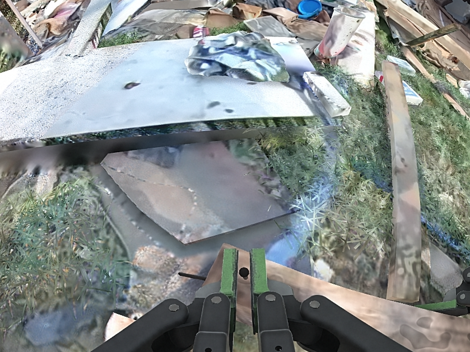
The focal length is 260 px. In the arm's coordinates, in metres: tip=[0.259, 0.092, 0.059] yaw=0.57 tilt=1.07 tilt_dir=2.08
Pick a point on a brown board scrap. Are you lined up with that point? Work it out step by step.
Brown board scrap: at (175, 195)
Going straight down, the gripper lands at: (242, 276)
Gap right in the image: about -0.063 m
Gap up in the image: about 0.100 m
Image right, in the arm's axes = (cos(yaw), sin(yaw)) = (cos(0.57), sin(0.57)) = (0.842, 0.540)
Image up, in the arm's axes = (-sin(yaw), cos(yaw)) = (-0.540, 0.842)
Move = gap right * image right + gap up * image up = -0.063 * (0.842, 0.540) + 0.100 * (-0.540, 0.842) = (-0.107, 0.050) m
Goal = tip + move = (0.259, 0.092) + (-0.107, 0.050) = (0.152, 0.142) m
Length of the move = sqrt((-0.107)^2 + 0.050^2) = 0.118 m
Lined up (within 0.02 m)? 0.118 >= 0.02, so no
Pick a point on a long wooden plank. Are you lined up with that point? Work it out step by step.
Long wooden plank: at (401, 275)
Going straight down, the gripper lands at: (242, 276)
Gap right in the image: about 0.156 m
Gap up in the image: about 0.006 m
Image right, in the arm's axes = (cos(yaw), sin(yaw)) = (cos(0.57), sin(0.57)) = (0.842, 0.540)
Image up, in the arm's axes = (-sin(yaw), cos(yaw)) = (-0.540, 0.842)
Move = gap right * image right + gap up * image up = 0.156 * (0.842, 0.540) + 0.006 * (-0.540, 0.842) = (0.128, 0.089) m
Goal = tip + move = (0.259, 0.092) + (0.128, 0.089) = (0.387, 0.181) m
Length of the move = sqrt(0.128^2 + 0.089^2) = 0.156 m
Lined up (within 0.02 m)? 0.156 >= 0.02, so no
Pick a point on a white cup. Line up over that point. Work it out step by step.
White cup: at (350, 19)
Going straight down, the gripper lands at: (242, 276)
Gap right in the image: about 0.168 m
Gap up in the image: about 0.354 m
Image right, in the arm's axes = (cos(yaw), sin(yaw)) = (cos(0.57), sin(0.57)) = (0.842, 0.540)
Image up, in the arm's axes = (-sin(yaw), cos(yaw)) = (-0.540, 0.842)
Move = gap right * image right + gap up * image up = 0.168 * (0.842, 0.540) + 0.354 * (-0.540, 0.842) = (-0.050, 0.389) m
Goal = tip + move = (0.259, 0.092) + (-0.050, 0.389) = (0.209, 0.481) m
Length of the move = sqrt((-0.050)^2 + 0.389^2) = 0.392 m
Lined up already (within 0.02 m)? 0.392 >= 0.02, so no
